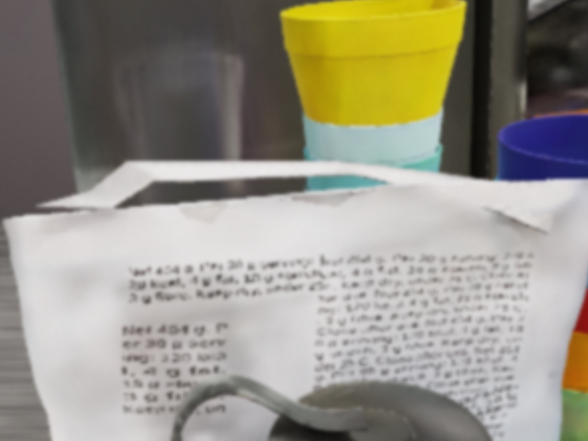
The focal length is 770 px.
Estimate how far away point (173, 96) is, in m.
0.703
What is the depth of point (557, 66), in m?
0.854
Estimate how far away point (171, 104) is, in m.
0.705
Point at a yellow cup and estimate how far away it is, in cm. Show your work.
Location: (348, 64)
Opposite edges: (292, 65), (454, 59)
Size in the image = √((454 − 292)² + (65 − 59)²) = 162 px
Physical size ≈ 7.5 cm
Depth = focal length × physical size ÷ size in the image = 770 × 7.5 ÷ 162 = 35.6 cm
